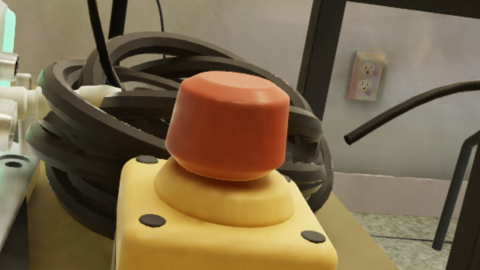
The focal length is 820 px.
Estimate the emergency stop button at (250,115)'s real width, not how big it looks in the image. 4.2 cm
Find the depth of the emergency stop button at (250,115). 27.7 cm
